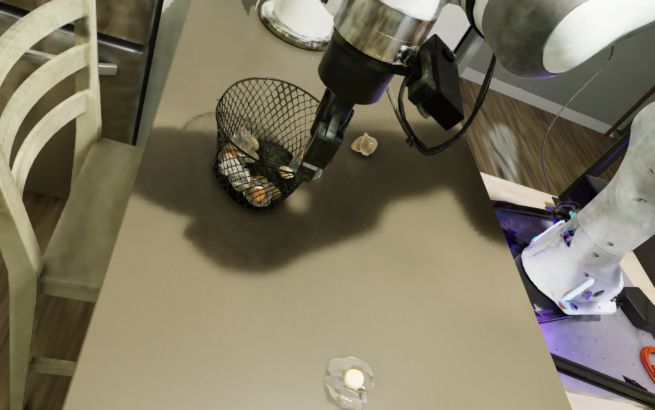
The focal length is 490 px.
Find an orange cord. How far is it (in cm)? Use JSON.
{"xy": [649, 366], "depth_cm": 98.1}
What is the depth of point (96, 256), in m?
0.88
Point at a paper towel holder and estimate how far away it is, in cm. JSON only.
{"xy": [267, 14], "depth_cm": 106.8}
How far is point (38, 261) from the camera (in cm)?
78.9
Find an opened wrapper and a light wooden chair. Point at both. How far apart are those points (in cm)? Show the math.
Opened wrapper: at (345, 364), depth ≈ 58.1 cm
Light wooden chair: at (87, 241), depth ≈ 89.0 cm
Offset across the image ≈ 47.4 cm
Depth offset = 89.0 − 58.1 = 30.9 cm
Total distance = √(offset across the image² + depth offset²) = √(47.4² + 30.9²) = 56.6 cm
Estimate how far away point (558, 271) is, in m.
0.93
